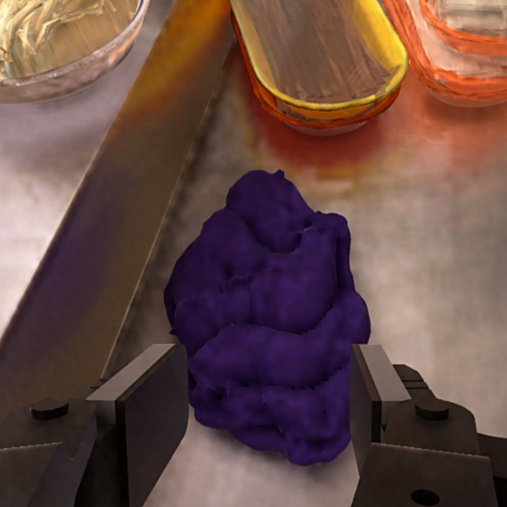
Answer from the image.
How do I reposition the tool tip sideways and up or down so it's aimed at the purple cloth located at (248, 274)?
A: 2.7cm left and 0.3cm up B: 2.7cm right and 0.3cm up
A
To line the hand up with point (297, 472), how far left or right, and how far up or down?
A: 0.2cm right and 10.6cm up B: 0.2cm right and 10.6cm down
B
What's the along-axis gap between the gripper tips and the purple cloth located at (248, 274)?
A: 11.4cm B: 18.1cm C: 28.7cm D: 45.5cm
B
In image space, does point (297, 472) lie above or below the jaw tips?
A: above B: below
B
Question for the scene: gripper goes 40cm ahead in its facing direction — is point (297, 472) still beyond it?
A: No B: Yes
A
